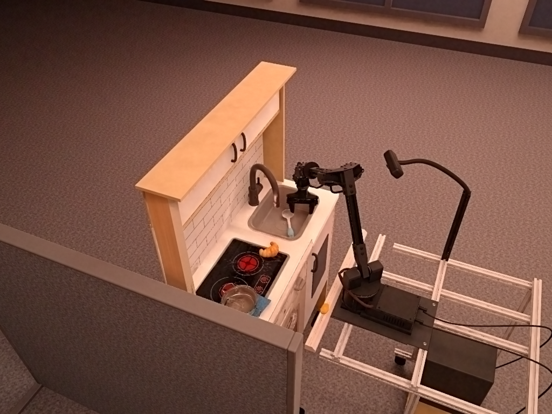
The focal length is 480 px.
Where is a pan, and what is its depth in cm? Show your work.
Position in the image: (245, 294)
Edges: (222, 290), (257, 303)
Apparent size = √((257 − 222)² + (303 − 290)²) = 37 px
Real size ≈ 10.4 cm
Distance from the camera = focal length × real size / apparent size = 480 × 10.4 / 37 = 134.9 cm
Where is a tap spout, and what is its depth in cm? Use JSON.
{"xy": [275, 200], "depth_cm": 147.6}
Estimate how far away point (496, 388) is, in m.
1.80
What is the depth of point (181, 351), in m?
1.11
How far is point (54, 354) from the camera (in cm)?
151.8
